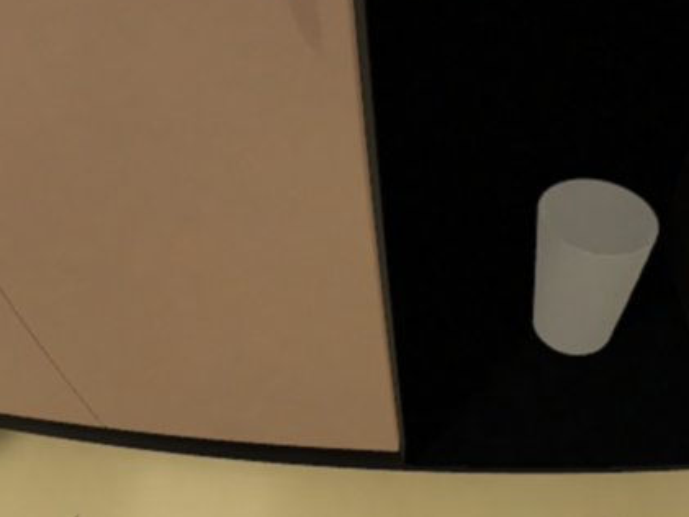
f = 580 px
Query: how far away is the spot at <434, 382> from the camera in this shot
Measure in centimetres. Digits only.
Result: 88.0
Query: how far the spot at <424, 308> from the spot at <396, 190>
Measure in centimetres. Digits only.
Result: 24.3
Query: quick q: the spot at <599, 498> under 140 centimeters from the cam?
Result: Yes.
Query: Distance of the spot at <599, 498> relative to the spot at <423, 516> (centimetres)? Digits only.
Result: 25.8
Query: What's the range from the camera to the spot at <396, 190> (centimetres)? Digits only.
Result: 109.6
